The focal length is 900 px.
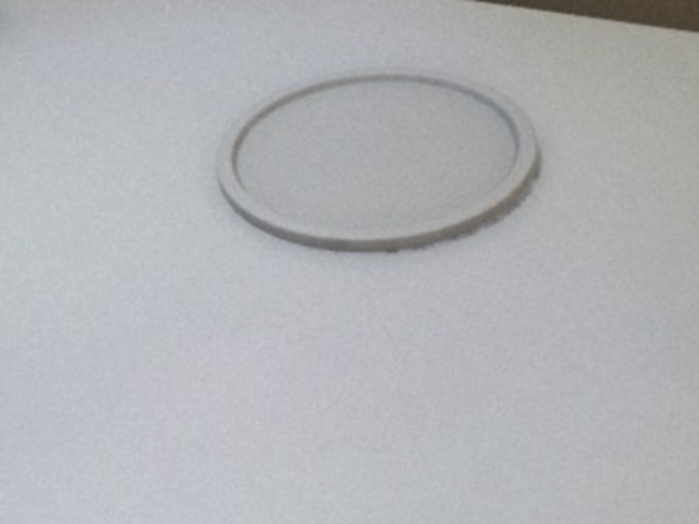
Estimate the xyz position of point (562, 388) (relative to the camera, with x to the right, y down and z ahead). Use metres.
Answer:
(0.049, 0.030, 0.212)

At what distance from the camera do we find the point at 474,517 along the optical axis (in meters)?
0.185

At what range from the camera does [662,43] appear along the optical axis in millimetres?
340

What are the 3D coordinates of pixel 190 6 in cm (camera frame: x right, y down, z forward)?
(-7.0, -11.0, 39.7)

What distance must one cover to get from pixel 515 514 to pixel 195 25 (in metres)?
0.265

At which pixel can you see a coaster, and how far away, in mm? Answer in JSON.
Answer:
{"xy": [297, 183], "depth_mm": 281}

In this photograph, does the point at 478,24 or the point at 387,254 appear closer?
the point at 387,254

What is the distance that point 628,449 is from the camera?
0.198m

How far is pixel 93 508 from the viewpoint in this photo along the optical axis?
0.190 m

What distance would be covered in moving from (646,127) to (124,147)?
0.170m

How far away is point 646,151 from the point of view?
287 millimetres

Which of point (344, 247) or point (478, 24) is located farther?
point (478, 24)

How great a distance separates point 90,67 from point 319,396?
0.205 metres

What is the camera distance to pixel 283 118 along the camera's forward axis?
312 mm

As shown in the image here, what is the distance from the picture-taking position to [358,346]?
227 mm

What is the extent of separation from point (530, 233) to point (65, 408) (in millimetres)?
135

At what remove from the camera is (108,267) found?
0.844 ft
